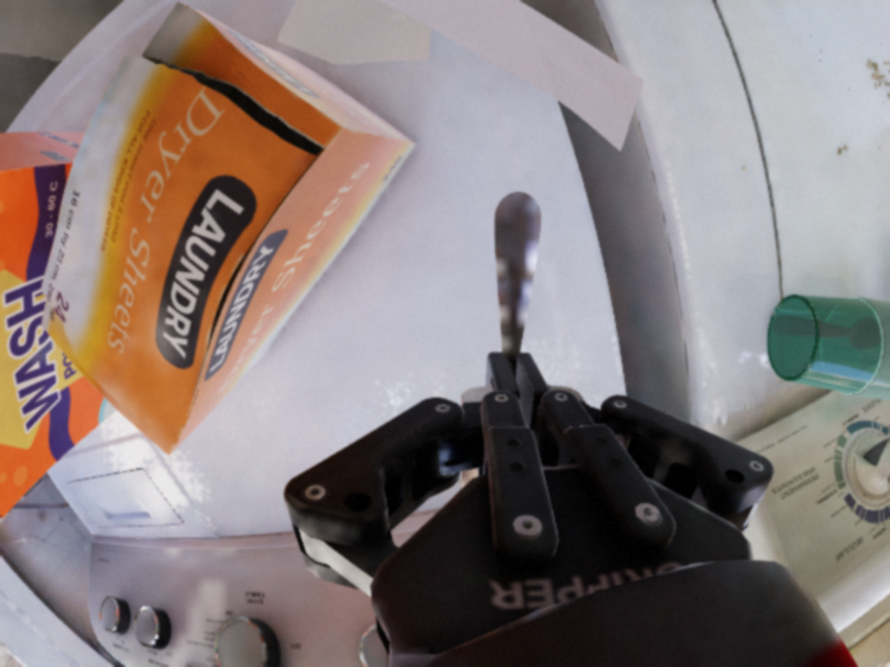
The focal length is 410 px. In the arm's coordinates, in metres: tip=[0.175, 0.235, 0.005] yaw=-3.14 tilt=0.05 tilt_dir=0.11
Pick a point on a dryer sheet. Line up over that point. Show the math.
Dryer sheet: at (502, 31)
Going straight down, the gripper lands at: (489, 304)
Offset right in the picture ≈ 0.000 m
Offset up in the picture ≈ 0.165 m
Picture right, in the arm's axes = (cos(yaw), sin(yaw)) = (cos(-3.14), sin(-3.14)) = (-1.000, -0.002)
Picture up, in the arm's axes = (-sin(yaw), cos(yaw)) = (0.002, -1.000)
Move = offset right * picture right + offset up * picture up = 0.000 * (-1.000, -0.002) + 0.165 * (0.002, -1.000) = (0.000, -0.165) m
Target = tip + move = (0.175, 0.235) + (0.000, -0.165) = (0.175, 0.070) m
Distance to move = sqrt(0.000^2 + (-0.165)^2) = 0.165 m
Lined up before moving (within 0.02 m)? 0.165 >= 0.02, so no
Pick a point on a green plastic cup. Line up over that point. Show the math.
Green plastic cup: at (857, 360)
Going straight down, the gripper lands at: (489, 304)
Offset right in the picture ≈ 0.273 m
Offset up in the picture ≈ -0.003 m
Picture right, in the arm's axes = (cos(yaw), sin(yaw)) = (cos(-3.14), sin(-3.14)) = (-1.000, -0.002)
Picture up, in the arm's axes = (-sin(yaw), cos(yaw)) = (0.002, -1.000)
Move = offset right * picture right + offset up * picture up = 0.273 * (-1.000, -0.002) + (-0.003) * (0.002, -1.000) = (-0.273, 0.002) m
Target = tip + move = (0.175, 0.235) + (-0.273, 0.002) = (-0.098, 0.237) m
Distance to move = sqrt((-0.273)^2 + 0.002^2) = 0.273 m
Lined up before moving (within 0.02 m)? 0.273 >= 0.02, so no
